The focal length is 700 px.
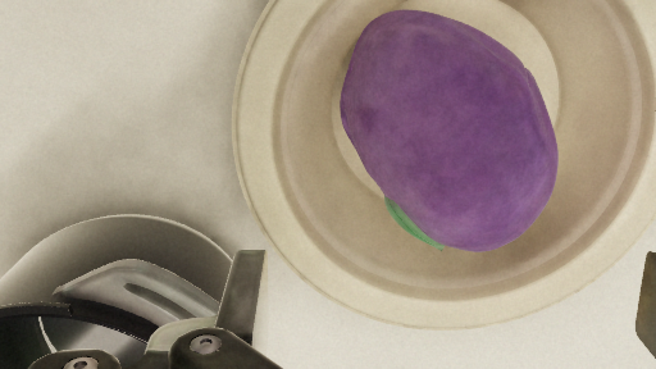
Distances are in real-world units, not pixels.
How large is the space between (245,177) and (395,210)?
54mm

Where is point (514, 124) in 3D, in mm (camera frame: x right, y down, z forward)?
(58, -18, 215)

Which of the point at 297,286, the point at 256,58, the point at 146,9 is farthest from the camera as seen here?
the point at 297,286

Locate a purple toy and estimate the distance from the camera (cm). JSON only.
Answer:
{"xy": [420, 109], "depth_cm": 21.2}

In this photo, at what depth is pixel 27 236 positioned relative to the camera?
0.957 ft

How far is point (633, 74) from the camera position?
240 mm

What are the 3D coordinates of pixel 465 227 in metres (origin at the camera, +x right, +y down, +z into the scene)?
(0.045, 0.014, 0.227)

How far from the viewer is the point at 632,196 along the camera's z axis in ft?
0.819

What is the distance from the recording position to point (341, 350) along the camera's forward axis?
31.6 centimetres

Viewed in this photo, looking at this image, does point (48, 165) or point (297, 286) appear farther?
point (297, 286)

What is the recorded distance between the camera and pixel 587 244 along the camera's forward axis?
258mm

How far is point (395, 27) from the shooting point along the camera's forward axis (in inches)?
8.71

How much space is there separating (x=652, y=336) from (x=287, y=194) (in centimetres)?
13.1

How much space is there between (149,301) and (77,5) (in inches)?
4.64

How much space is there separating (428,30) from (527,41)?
6.4 cm

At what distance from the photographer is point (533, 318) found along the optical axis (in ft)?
1.023

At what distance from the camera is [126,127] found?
0.902ft

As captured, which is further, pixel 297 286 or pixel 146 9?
pixel 297 286
